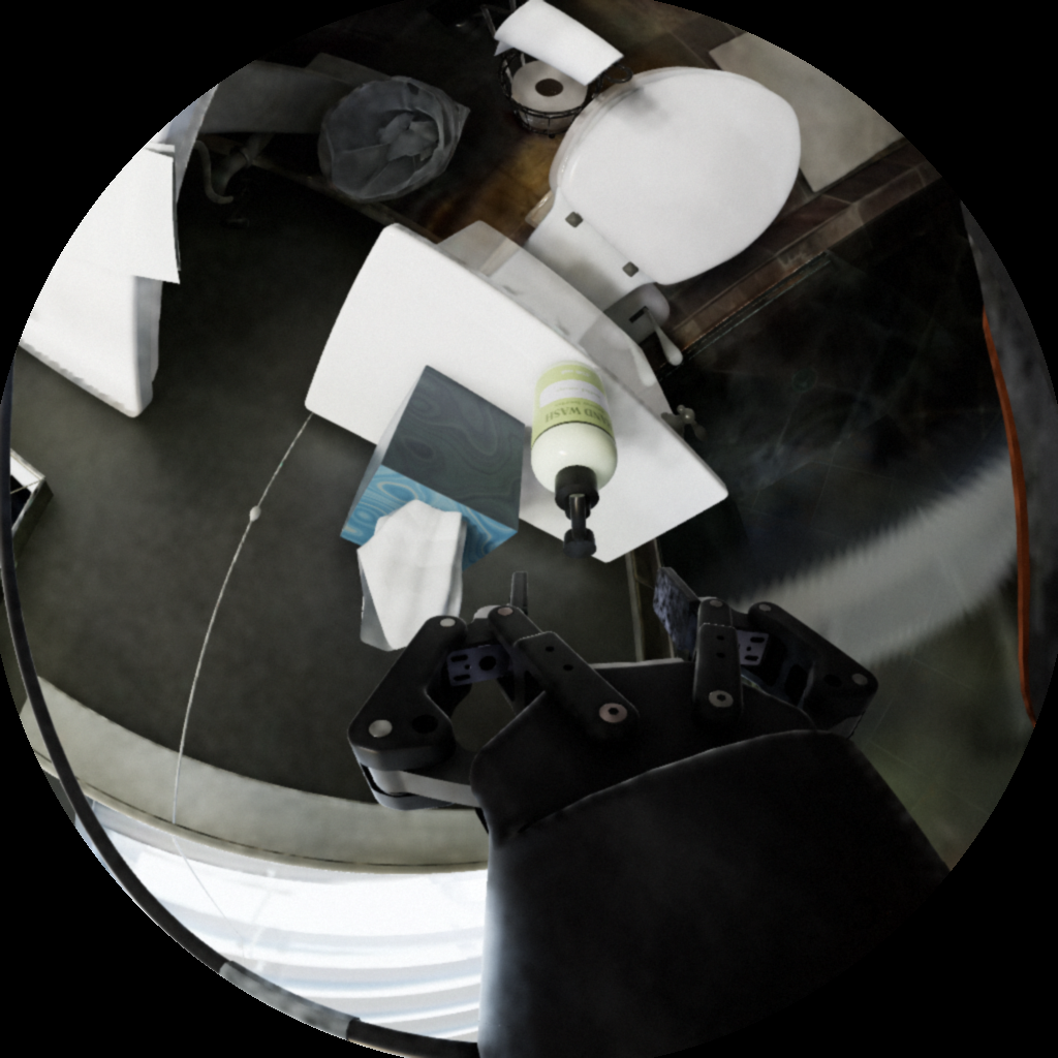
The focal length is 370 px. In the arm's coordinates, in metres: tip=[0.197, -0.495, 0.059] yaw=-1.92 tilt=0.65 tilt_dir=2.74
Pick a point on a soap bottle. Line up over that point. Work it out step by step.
Soap bottle: at (577, 467)
Going straight down, the gripper lands at: (579, 432)
Offset right in the picture ~ -0.001 m
Offset up in the picture ~ -0.015 m
Picture right, in the arm's axes = (cos(yaw), sin(yaw)) = (cos(-1.92), sin(-1.92)) = (-0.342, -0.940)
Picture up, in the arm's axes = (-sin(yaw), cos(yaw)) = (0.940, -0.342)
Move = offset right * picture right + offset up * picture up = -0.001 * (-0.342, -0.940) + (-0.015) * (0.940, -0.342) = (-0.014, 0.006) m
Goal = tip + move = (0.197, -0.495) + (-0.014, 0.006) = (0.183, -0.489) m
Length of the move = sqrt((-0.014)**2 + 0.006**2) = 0.015 m
Lined up before the move (within 0.02 m)? 0.015 < 0.02, so yes
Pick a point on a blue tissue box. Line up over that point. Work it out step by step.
Blue tissue box: at (427, 449)
Going straight down, the gripper lands at: (579, 432)
Offset right in the picture ~ -0.105 m
Offset up in the picture ~ -0.020 m
Picture right, in the arm's axes = (cos(yaw), sin(yaw)) = (cos(-1.92), sin(-1.92)) = (-0.342, -0.940)
Picture up, in the arm's axes = (-sin(yaw), cos(yaw)) = (0.940, -0.342)
Move = offset right * picture right + offset up * picture up = -0.105 * (-0.342, -0.940) + (-0.020) * (0.940, -0.342) = (0.017, 0.106) m
Goal = tip + move = (0.197, -0.495) + (0.017, 0.106) = (0.214, -0.389) m
Length of the move = sqrt(0.017**2 + 0.106**2) = 0.107 m
Lined up before the move (within 0.02 m)? 0.107 >= 0.02, so no
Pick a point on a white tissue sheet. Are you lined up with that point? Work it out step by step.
White tissue sheet: at (423, 565)
Going straight down, the gripper lands at: (579, 432)
Offset right in the picture ~ -0.102 m
Offset up in the picture ~ -0.062 m
Picture right, in the arm's axes = (cos(yaw), sin(yaw)) = (cos(-1.92), sin(-1.92)) = (-0.342, -0.940)
Picture up, in the arm's axes = (-sin(yaw), cos(yaw)) = (0.940, -0.342)
Move = offset right * picture right + offset up * picture up = -0.102 * (-0.342, -0.940) + (-0.062) * (0.940, -0.342) = (-0.023, 0.117) m
Goal = tip + move = (0.197, -0.495) + (-0.023, 0.117) = (0.174, -0.378) m
Length of the move = sqrt((-0.023)**2 + 0.117**2) = 0.119 m
Lined up (within 0.02 m)? 0.119 >= 0.02, so no
